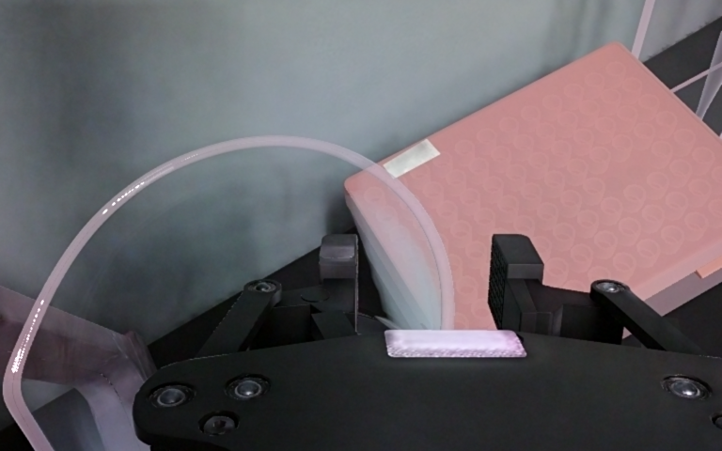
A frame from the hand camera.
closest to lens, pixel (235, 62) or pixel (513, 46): Pixel (235, 62)
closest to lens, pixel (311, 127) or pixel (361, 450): Pixel (361, 450)
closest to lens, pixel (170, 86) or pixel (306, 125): Pixel (170, 86)
